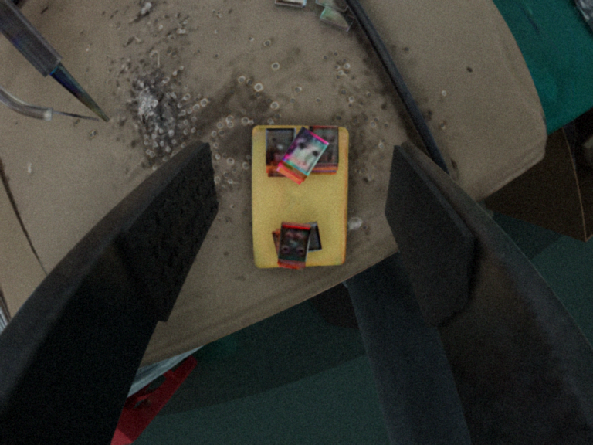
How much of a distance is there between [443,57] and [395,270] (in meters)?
0.534

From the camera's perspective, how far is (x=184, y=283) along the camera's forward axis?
0.140 meters

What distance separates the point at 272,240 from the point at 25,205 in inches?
6.33

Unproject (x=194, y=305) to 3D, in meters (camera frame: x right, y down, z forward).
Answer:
(-0.053, 0.044, 0.144)

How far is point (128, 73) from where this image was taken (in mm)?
115

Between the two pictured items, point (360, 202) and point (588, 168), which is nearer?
point (360, 202)

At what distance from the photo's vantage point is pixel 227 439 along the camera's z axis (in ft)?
3.886

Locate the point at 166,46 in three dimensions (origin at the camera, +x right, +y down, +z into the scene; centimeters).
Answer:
(-6.2, -8.4, 11.3)

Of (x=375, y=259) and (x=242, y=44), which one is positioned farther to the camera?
(x=375, y=259)

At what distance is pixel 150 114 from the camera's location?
117 millimetres

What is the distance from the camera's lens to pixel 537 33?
0.108 meters

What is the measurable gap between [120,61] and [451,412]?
39.4cm

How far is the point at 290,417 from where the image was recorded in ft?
3.669

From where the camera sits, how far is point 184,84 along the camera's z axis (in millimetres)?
117

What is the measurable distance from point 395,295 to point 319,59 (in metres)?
0.466

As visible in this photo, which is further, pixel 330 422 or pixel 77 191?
pixel 330 422

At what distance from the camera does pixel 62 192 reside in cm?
12.7
